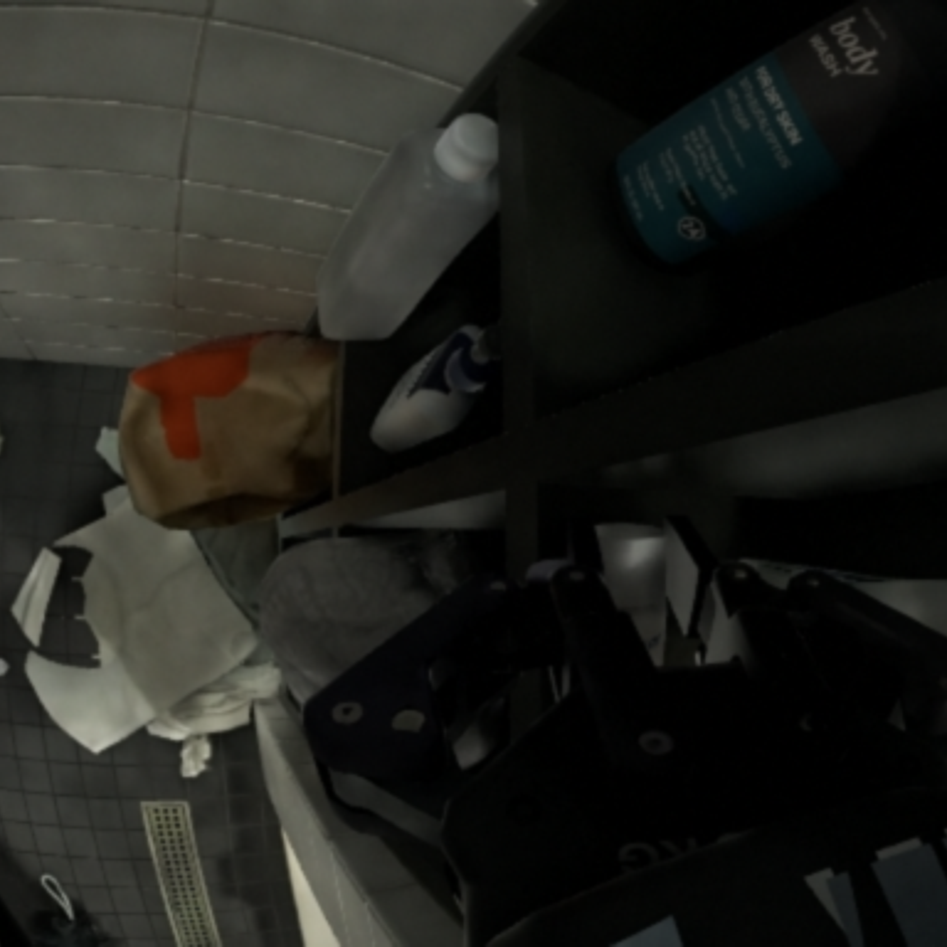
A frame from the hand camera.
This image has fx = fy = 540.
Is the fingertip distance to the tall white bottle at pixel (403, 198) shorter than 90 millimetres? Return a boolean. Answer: False
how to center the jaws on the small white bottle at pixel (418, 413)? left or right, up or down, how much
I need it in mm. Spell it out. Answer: Ninety-six millimetres left; ten millimetres up.
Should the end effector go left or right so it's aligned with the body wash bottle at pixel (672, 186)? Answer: Right.
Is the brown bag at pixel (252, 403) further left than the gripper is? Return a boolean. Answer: True
